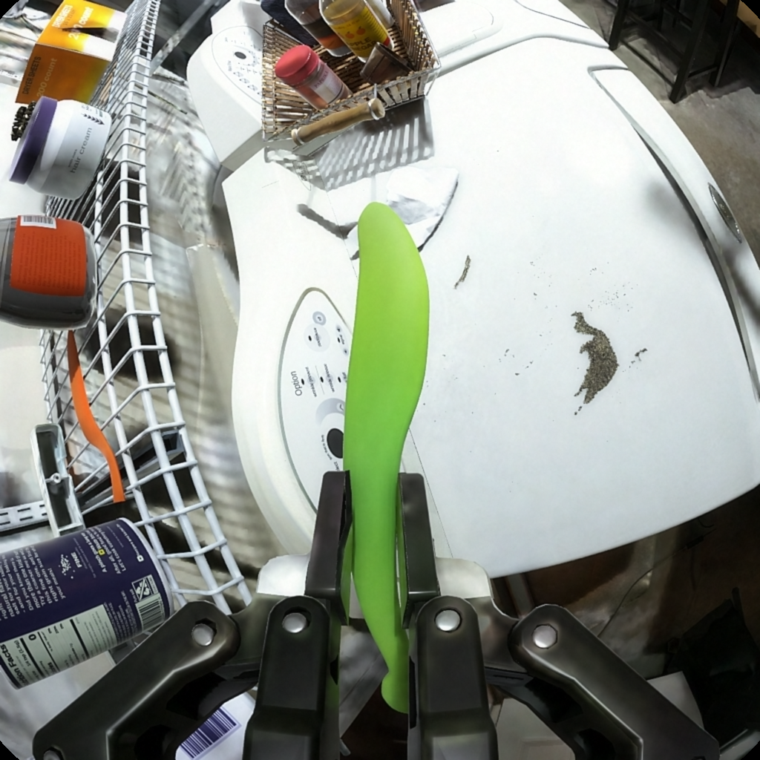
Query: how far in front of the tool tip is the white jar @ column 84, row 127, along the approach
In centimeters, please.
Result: 22.0
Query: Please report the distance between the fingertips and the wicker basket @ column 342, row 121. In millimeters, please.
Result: 377
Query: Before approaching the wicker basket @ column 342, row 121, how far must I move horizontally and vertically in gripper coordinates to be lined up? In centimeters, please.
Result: 3.9 left / 15.0 up
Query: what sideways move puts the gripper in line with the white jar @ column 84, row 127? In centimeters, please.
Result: 27.2 left
